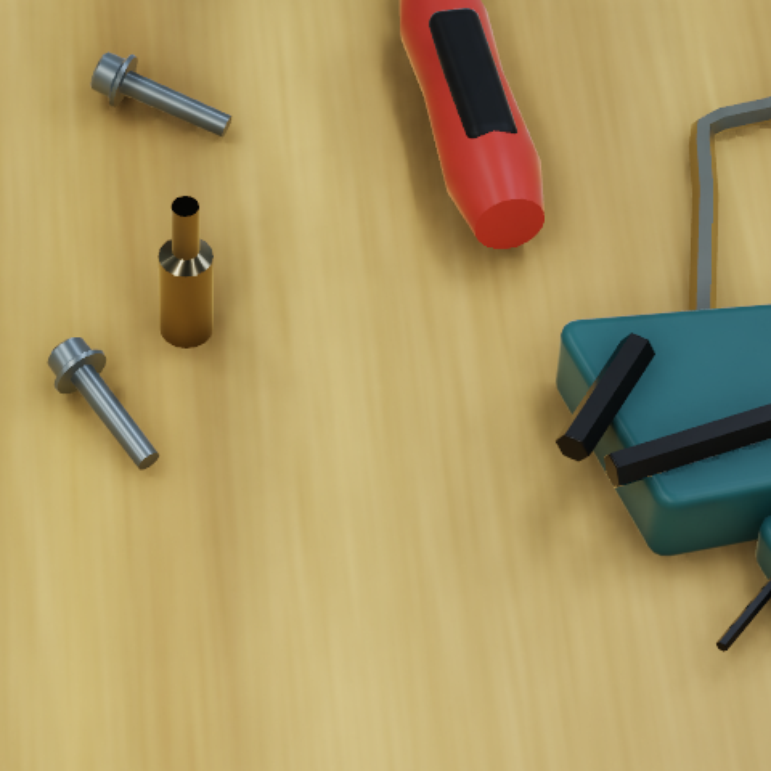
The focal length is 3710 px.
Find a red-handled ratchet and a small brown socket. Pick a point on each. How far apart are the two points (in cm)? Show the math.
Red-handled ratchet: pixel (463, 92), depth ≈ 83.3 cm
Small brown socket: pixel (177, 326), depth ≈ 81.0 cm
Offset across the image ≈ 8.3 cm
Depth offset = 83.3 - 81.0 = 2.3 cm
Straight-line distance = sqrt(offset across the image^2 + depth offset^2) = sqrt(8.3^2 + 2.3^2) = 8.6 cm
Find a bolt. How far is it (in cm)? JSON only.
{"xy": [110, 77], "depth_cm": 85.4}
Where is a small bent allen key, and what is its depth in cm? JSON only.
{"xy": [744, 118], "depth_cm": 85.3}
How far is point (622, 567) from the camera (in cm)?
77.7
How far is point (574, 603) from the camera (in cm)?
77.1
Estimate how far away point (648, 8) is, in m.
0.88
